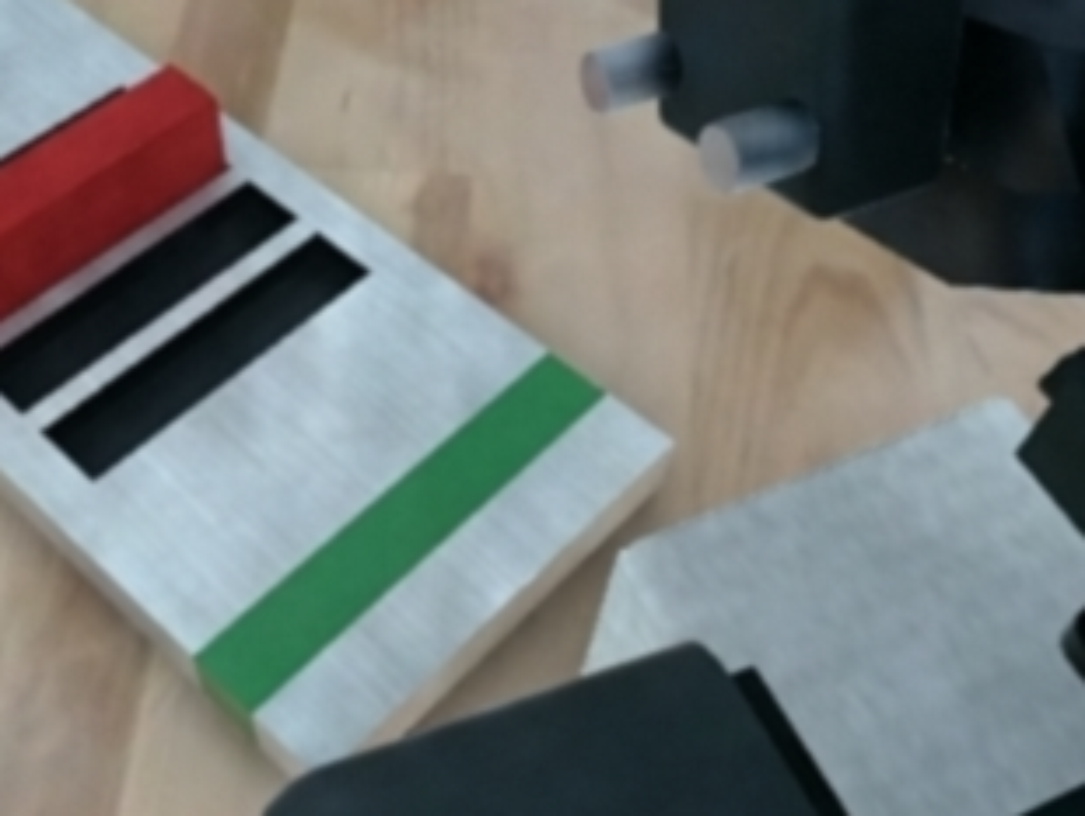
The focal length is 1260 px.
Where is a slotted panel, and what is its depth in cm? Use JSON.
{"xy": [295, 453], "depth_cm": 21.8}
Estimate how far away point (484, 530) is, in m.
0.21
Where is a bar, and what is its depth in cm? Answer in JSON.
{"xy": [78, 180], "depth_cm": 22.7}
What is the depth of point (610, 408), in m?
0.22
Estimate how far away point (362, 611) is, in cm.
20.2
